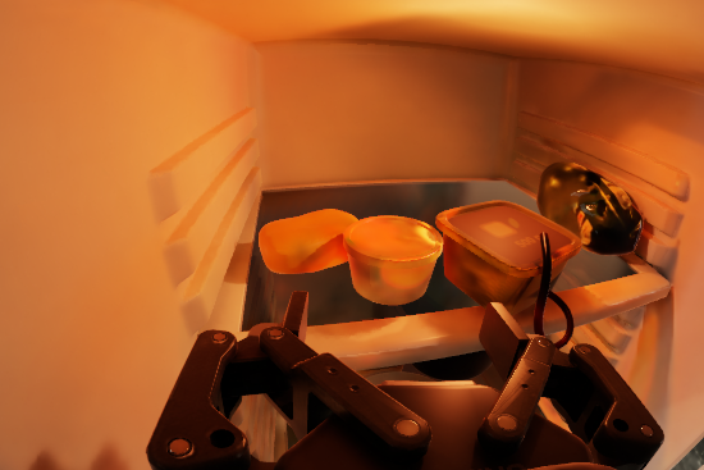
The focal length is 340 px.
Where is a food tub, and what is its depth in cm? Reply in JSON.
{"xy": [520, 250], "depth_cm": 23.4}
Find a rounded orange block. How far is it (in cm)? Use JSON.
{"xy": [287, 241], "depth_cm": 29.3}
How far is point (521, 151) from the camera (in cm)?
51.2
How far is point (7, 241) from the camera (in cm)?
7.1
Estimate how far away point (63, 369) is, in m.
0.09
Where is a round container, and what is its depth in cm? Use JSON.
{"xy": [389, 275], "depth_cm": 25.2}
